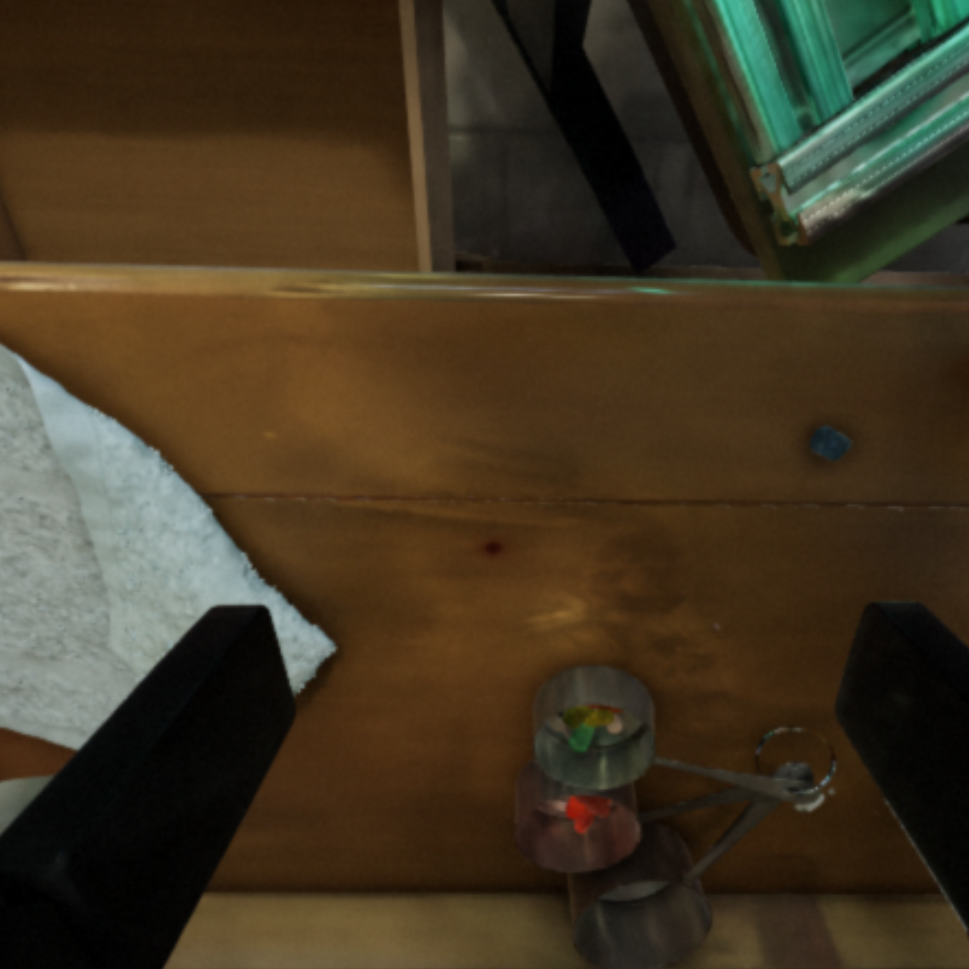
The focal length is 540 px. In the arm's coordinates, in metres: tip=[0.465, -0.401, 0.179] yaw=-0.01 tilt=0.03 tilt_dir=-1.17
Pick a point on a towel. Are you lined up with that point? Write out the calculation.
Towel: at (73, 509)
Going straight down, the gripper lands at: (547, 395)
Error right in the picture ≈ -0.204 m
Error up in the picture ≈ -0.049 m
Picture right, in the arm's axes = (cos(yaw), sin(yaw)) = (cos(-0.01), sin(-0.01)) = (1.000, -0.010)
Picture up, in the arm's axes = (-sin(yaw), cos(yaw)) = (0.010, 1.000)
Move = error right × picture right + error up × picture up = -0.204 × (1.000, -0.010) + (-0.049) × (0.010, 1.000) = (-0.204, -0.047) m
New position = tip + move = (0.465, -0.401) + (-0.204, -0.047) = (0.261, -0.448) m
Length of the move = √((-0.204)² + (-0.047)²) = 0.209 m
Lined up (within 0.02 m)? 0.209 ≥ 0.02, so no
